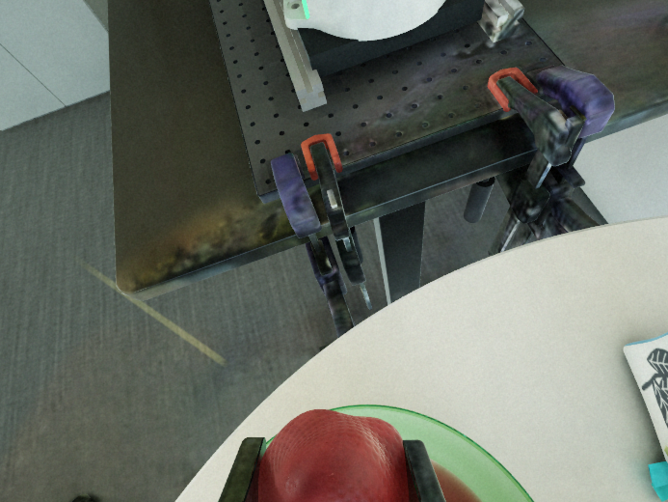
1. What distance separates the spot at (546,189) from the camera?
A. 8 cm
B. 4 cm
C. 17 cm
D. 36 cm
D
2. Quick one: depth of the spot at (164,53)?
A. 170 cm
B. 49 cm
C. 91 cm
B
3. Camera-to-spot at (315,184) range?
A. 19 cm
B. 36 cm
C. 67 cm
B
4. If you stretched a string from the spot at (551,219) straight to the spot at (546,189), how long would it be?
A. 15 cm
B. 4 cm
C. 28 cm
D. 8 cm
B
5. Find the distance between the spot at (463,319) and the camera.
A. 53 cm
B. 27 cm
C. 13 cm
B
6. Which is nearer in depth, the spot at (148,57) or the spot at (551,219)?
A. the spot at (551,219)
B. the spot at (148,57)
A
